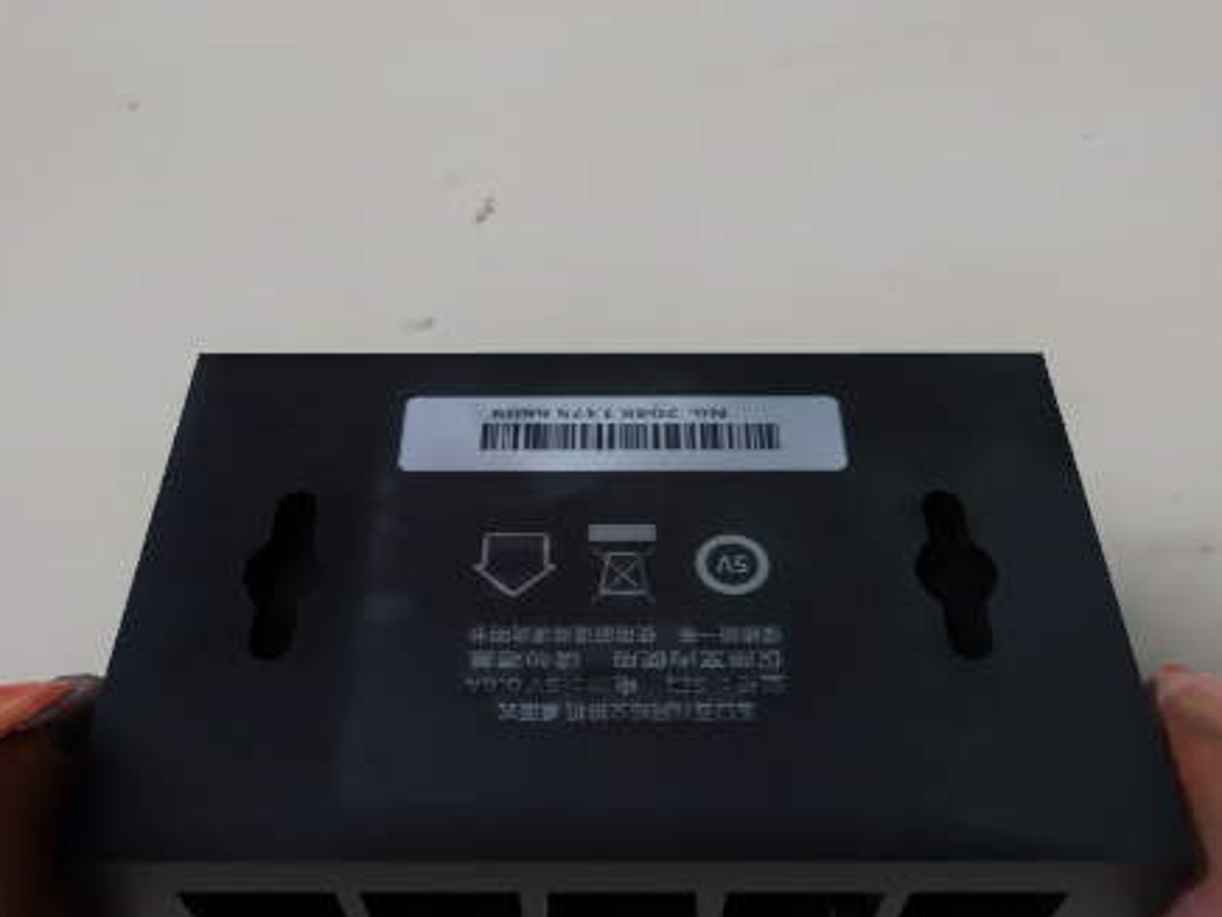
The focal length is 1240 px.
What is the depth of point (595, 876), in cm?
9.1
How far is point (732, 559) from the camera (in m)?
0.105
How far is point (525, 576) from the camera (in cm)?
10.4
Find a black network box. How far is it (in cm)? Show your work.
Position in the image: (937, 663)
Edge pixels: (110, 661), (1137, 661)
Size in pixels = 1137 - 110 = 1027 px
Real size ~ 8.2 cm
Distance from the camera = focal length * real size / size in pixels = 1240 * 8.2 / 1027 = 9.9 cm
